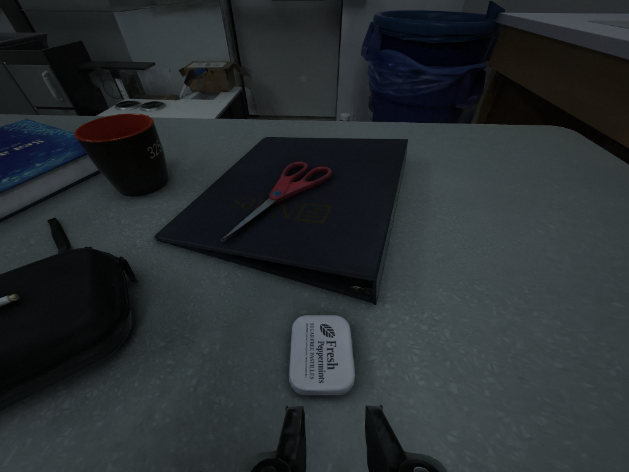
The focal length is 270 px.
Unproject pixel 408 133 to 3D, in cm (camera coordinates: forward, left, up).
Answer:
(53.5, -18.7, 20.4)

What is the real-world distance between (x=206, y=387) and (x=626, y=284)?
0.41 metres

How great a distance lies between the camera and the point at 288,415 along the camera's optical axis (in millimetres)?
112

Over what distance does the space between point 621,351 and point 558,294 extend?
5.8 cm

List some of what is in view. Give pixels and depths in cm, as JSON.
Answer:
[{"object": "black cup", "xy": [127, 149], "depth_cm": 32.9}, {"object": "small white case", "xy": [330, 334], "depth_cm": 21.8}, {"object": "red scissors", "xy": [290, 186], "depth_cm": 34.2}]

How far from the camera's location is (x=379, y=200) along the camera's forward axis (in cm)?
31.2

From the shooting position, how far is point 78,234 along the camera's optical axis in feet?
1.06

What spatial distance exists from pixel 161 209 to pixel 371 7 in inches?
69.14

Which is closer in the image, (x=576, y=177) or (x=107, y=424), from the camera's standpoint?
(x=107, y=424)

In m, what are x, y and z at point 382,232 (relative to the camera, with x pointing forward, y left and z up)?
(0.272, -0.069, 0.003)

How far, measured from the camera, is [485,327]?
238 millimetres

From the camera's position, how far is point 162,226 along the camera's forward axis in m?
0.33

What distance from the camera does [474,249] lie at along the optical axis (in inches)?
12.06

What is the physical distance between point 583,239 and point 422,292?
0.23 metres

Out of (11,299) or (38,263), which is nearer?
(11,299)

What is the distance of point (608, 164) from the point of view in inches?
17.64

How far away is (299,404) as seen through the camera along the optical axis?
7.66 inches

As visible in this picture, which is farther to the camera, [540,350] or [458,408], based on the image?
[540,350]
